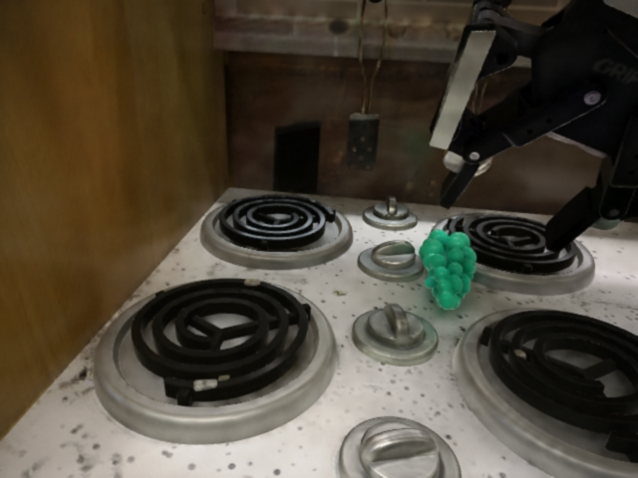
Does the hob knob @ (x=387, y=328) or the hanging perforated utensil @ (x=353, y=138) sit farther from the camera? The hanging perforated utensil
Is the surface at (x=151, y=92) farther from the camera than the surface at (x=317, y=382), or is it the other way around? The surface at (x=151, y=92)
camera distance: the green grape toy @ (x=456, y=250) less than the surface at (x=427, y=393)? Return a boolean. False
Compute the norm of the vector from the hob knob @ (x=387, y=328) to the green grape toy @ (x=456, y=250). 79 millimetres
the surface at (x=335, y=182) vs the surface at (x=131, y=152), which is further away The surface at (x=335, y=182)
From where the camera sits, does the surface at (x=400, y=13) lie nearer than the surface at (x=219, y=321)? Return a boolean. False
